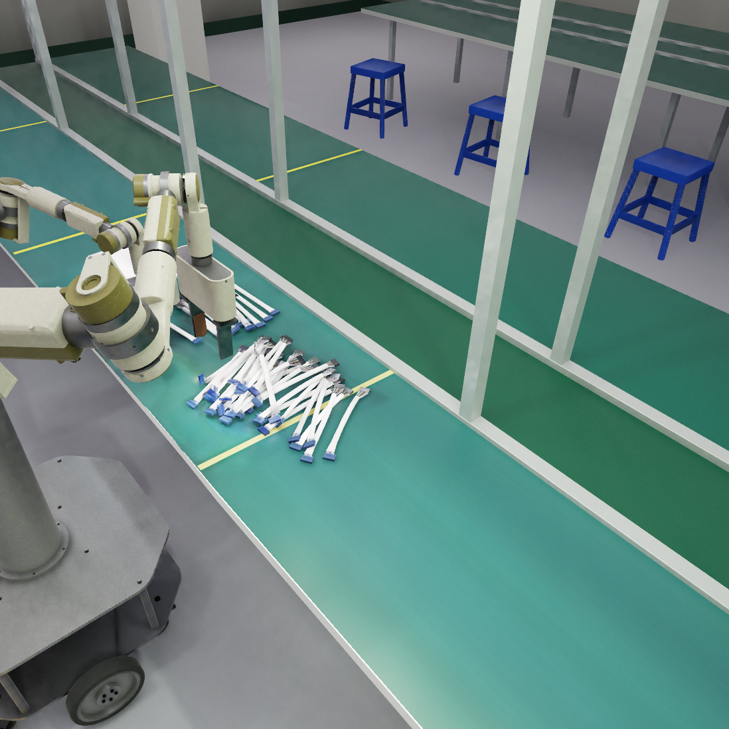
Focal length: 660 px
- lens-to-cable harness at (309, 405) distance (m): 1.5
- distance camera to the spot at (440, 496) (m): 1.4
- camera-nearest of the spot at (694, 718) and the spot at (44, 468): spot at (694, 718)
- the spot at (565, 378) distance from lens (m): 1.7
- estimated depth of the spot at (37, 265) (m): 2.1
- the spot at (52, 153) camera depth (m): 2.8
